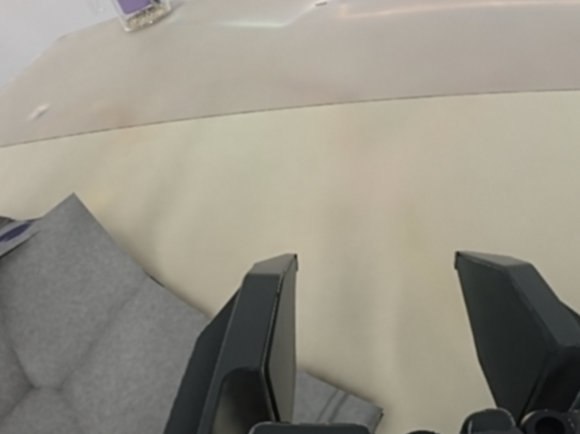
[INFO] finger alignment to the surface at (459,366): Right 3.8 centimetres and down 6.2 centimetres.
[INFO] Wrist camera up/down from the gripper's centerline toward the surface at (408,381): Down.
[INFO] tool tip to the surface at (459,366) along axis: 1.3 centimetres.
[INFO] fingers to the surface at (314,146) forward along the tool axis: 15.3 centimetres.
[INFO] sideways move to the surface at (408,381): Right 1.7 centimetres.
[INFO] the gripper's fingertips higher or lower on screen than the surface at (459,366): Higher.
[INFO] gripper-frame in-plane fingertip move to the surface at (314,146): Left 2.3 centimetres and down 1.3 centimetres.
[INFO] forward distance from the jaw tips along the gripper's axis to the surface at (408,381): 1.1 centimetres.
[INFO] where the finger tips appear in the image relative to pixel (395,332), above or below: Above.
